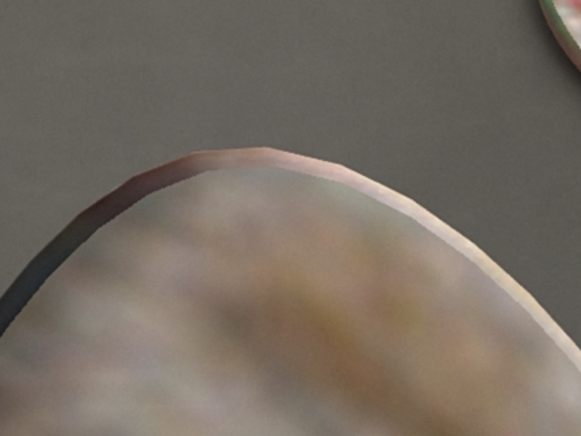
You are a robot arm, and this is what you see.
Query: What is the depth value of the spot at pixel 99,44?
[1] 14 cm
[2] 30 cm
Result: [2] 30 cm
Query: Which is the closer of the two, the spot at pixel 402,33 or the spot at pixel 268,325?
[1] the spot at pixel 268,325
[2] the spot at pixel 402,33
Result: [1] the spot at pixel 268,325
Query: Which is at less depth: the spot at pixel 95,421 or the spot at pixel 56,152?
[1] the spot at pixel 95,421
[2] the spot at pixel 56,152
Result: [1] the spot at pixel 95,421
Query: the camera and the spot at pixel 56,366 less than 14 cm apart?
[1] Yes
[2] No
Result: [1] Yes
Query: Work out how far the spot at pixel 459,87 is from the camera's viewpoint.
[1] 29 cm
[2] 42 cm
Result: [1] 29 cm
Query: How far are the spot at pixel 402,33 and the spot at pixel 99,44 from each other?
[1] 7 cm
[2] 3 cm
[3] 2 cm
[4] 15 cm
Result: [1] 7 cm
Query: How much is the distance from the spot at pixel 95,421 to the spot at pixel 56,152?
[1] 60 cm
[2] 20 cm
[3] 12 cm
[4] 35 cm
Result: [2] 20 cm
